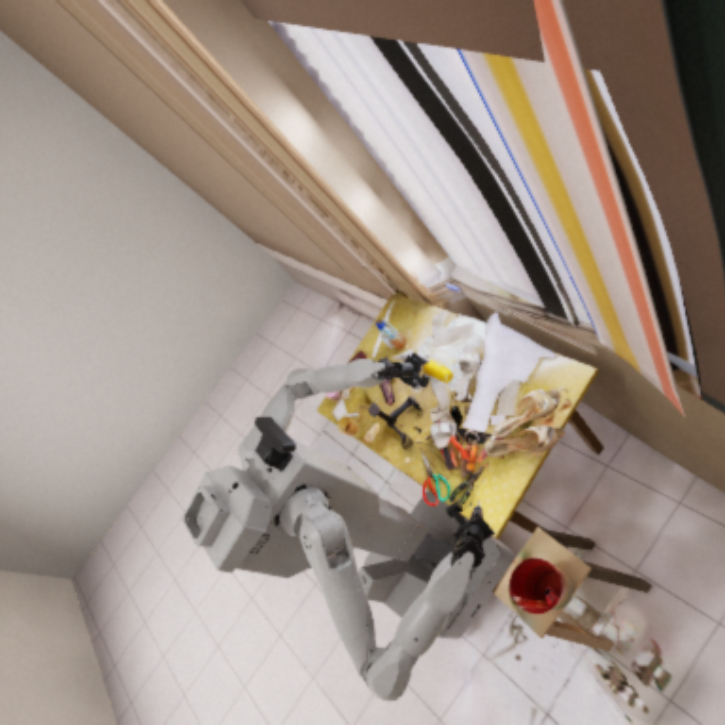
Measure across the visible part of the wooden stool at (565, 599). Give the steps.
Physical size ≈ 31.5 cm
Edges: (540, 636), (591, 562)
Apparent size = sqrt((591 - 540)^2 + (636 - 562)^2) = 90 px
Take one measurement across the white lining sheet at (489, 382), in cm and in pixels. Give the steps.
Physical size ≈ 42.0 cm
Edges: (462, 424), (522, 335)
Apparent size = sqrt((522 - 462)^2 + (424 - 335)^2) = 107 px
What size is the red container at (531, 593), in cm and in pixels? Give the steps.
Physical size ≈ 21.3 cm
Edges: (508, 585), (572, 585)
Apparent size = 572 - 508 = 64 px
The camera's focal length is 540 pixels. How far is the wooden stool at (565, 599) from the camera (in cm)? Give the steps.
Distance from the camera = focal length * physical size / apparent size = 540 * 31.5 / 90 = 189.0 cm
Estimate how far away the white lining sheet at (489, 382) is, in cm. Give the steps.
Distance from the camera = focal length * physical size / apparent size = 540 * 42.0 / 107 = 212.0 cm
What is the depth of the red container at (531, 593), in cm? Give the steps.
Distance from the camera = focal length * physical size / apparent size = 540 * 21.3 / 64 = 179.7 cm
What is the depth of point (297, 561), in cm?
176.3
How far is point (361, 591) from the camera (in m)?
1.538
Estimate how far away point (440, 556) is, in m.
2.444
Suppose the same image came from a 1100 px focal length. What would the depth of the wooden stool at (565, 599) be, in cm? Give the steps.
Distance from the camera = focal length * physical size / apparent size = 1100 * 31.5 / 90 = 385.0 cm
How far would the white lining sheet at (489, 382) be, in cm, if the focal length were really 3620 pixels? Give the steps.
Distance from the camera = focal length * physical size / apparent size = 3620 * 42.0 / 107 = 1420.9 cm
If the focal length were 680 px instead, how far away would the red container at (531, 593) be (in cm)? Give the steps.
Distance from the camera = focal length * physical size / apparent size = 680 * 21.3 / 64 = 226.3 cm
